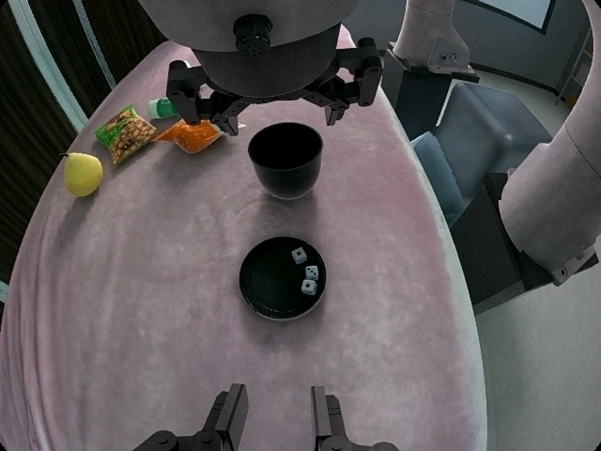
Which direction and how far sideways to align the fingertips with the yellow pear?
Left 33.6 cm
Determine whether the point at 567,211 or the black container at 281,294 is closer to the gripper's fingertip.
The black container at 281,294
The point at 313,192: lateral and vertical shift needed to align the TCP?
Right 2.7 cm, then up 11.4 cm
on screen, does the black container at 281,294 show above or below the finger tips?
Above
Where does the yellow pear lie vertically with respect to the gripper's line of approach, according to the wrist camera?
Up 17.1 cm
